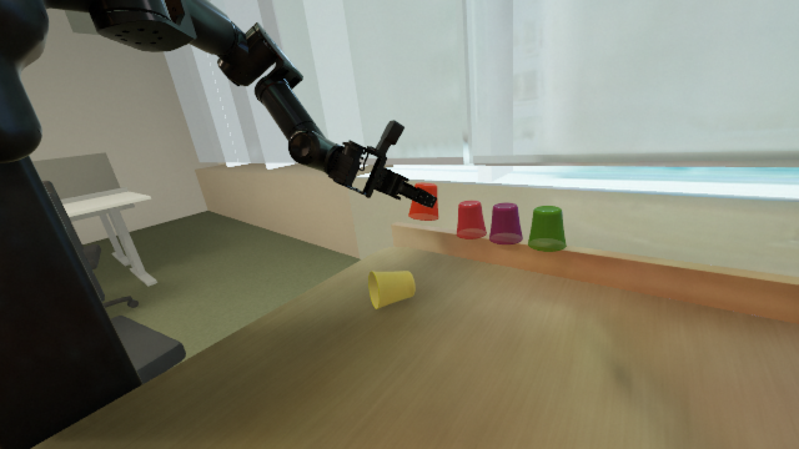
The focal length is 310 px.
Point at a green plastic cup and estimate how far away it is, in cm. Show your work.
Pixel: (547, 235)
Edges: (547, 206), (547, 251)
Size in the image = 251 - 206 = 45 px
Physical size ≈ 9.7 cm
Depth = focal length * physical size / size in the image = 310 * 9.7 / 45 = 66.8 cm
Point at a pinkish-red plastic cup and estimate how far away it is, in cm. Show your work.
Pixel: (473, 215)
Edges: (471, 201), (471, 239)
Size in the image = 239 - 201 = 38 px
Physical size ≈ 9.4 cm
Depth = focal length * physical size / size in the image = 310 * 9.4 / 38 = 76.7 cm
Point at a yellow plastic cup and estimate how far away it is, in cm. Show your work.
Pixel: (390, 291)
Edges: (392, 271), (392, 303)
Size in the image = 303 - 271 = 32 px
Physical size ≈ 6.2 cm
Depth = focal length * physical size / size in the image = 310 * 6.2 / 32 = 60.1 cm
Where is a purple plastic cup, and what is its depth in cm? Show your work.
Pixel: (506, 233)
Edges: (506, 202), (506, 244)
Size in the image = 244 - 202 = 42 px
Physical size ≈ 9.9 cm
Depth = focal length * physical size / size in the image = 310 * 9.9 / 42 = 73.1 cm
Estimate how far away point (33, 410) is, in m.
0.452
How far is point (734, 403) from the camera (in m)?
0.365
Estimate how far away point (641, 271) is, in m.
0.576
